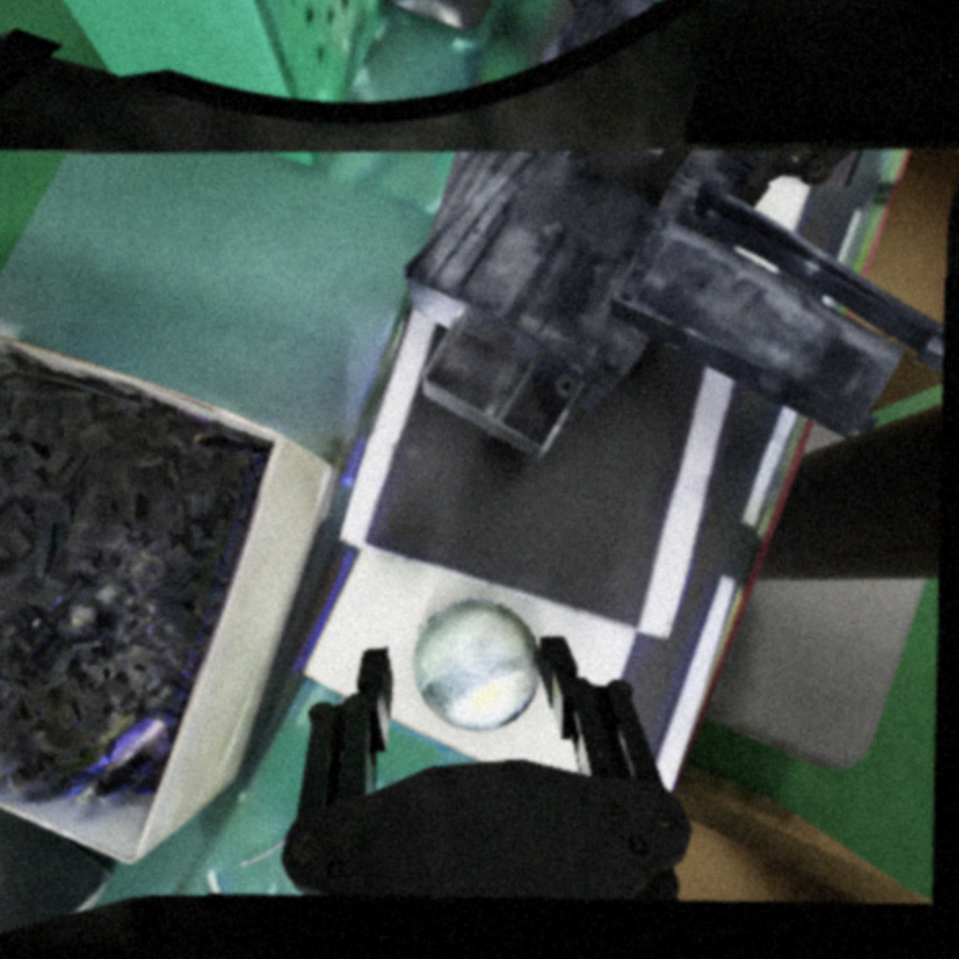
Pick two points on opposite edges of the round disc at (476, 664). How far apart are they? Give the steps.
Actual span ~ 5.2 cm
Endpoints: (476, 598), (476, 730)
Span in the image = 730 - 598 = 132 px
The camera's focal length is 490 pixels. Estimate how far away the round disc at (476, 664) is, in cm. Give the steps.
Distance = focal length * actual span / span in the image = 490 * 5.2 / 132 = 19.3 cm
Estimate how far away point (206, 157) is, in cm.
25.5
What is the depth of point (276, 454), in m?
0.162
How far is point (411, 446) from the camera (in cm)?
22.2
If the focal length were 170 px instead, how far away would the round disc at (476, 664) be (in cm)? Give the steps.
Distance = focal length * actual span / span in the image = 170 * 5.2 / 132 = 6.7 cm
